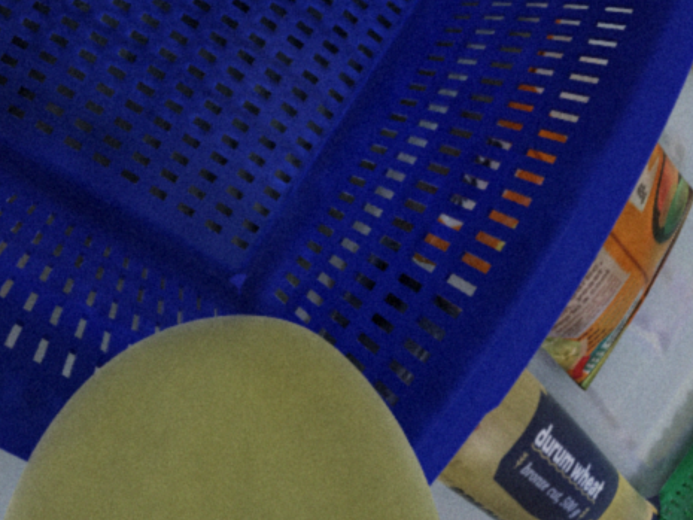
which one is more distant point (544, 429) or point (122, 15) point (544, 429)
Find the distance between point (412, 416) and the camera. Measure in inches. about 5.7 inches
Where along the depth axis is point (227, 406), counting from the camera? Measure in inches. about 2.1 inches
If you measured from the camera, would point (632, 204) or point (35, 455) be closer? point (35, 455)
Using depth, how far is point (632, 204) from point (35, 455)? Measure in inches. about 9.8 inches
Tell me the distance between the camera and point (690, 258). Measure in inches. about 12.7 inches
Determine the distance from point (227, 406) to point (412, 416). Measure in inches. about 3.9 inches
